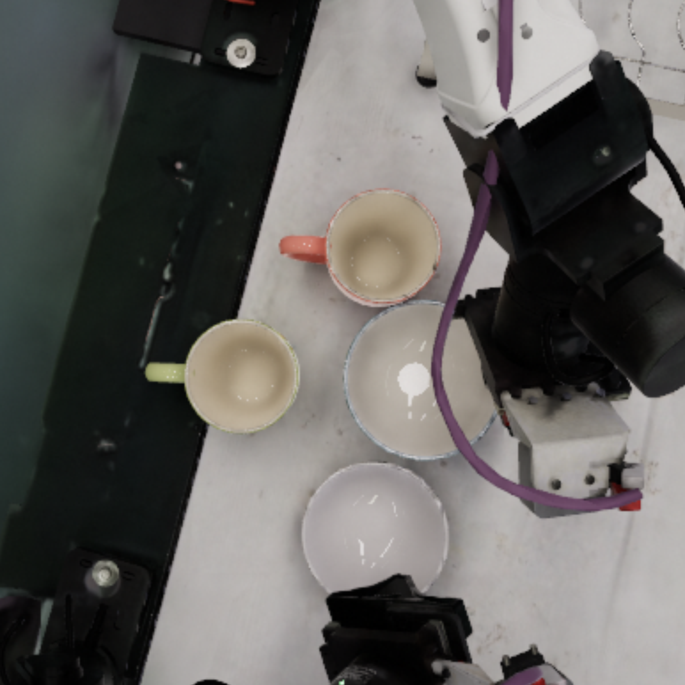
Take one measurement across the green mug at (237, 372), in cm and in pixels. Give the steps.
Real size: about 8.2 cm
Edges: (195, 342), (287, 409)
Apparent size = sqrt((287 - 195)^2 + (409 - 342)^2) = 114 px
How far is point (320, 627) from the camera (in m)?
0.71
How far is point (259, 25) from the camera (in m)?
0.73
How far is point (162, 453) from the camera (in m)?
0.73
